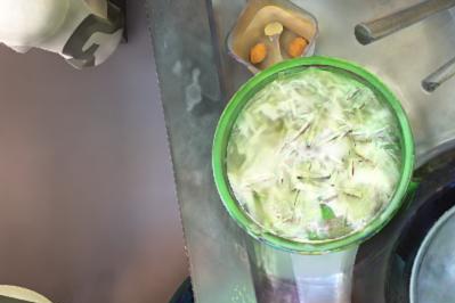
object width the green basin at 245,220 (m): 0.24
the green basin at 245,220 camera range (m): 1.54
